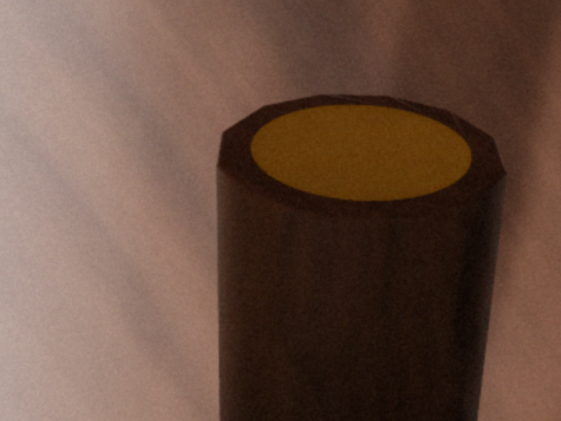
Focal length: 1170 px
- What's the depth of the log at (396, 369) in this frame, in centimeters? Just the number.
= 7.1
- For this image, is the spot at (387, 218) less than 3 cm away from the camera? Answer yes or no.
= No.
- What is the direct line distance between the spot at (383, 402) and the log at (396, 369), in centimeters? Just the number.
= 0.3
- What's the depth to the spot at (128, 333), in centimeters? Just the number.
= 15.9
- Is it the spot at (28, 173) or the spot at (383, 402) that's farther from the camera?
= spot at (28, 173)
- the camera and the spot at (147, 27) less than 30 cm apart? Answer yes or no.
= Yes.
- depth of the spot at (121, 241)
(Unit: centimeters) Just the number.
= 15.4
